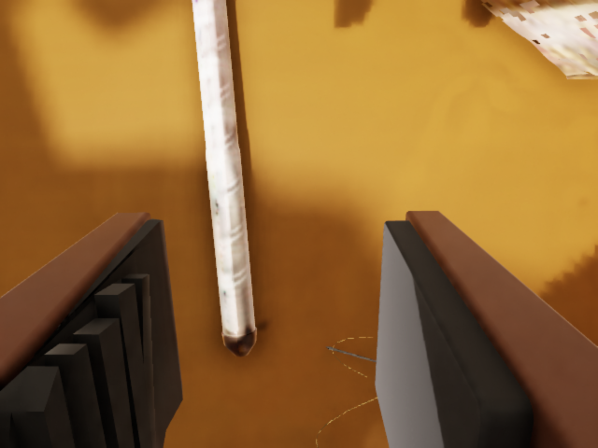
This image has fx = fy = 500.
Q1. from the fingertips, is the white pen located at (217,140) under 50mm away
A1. Nope.

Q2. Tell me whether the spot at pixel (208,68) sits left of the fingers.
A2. Yep.

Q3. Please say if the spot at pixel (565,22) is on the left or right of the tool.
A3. Right, as far as I can tell.

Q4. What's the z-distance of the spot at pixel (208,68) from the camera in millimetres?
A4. It's roughly 134mm from the lens.

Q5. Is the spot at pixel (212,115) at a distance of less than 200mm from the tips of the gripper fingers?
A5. Yep.

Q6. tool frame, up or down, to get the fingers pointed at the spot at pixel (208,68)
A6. You'd move up.

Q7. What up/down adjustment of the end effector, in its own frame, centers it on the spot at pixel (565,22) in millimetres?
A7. Approximately 39mm up.

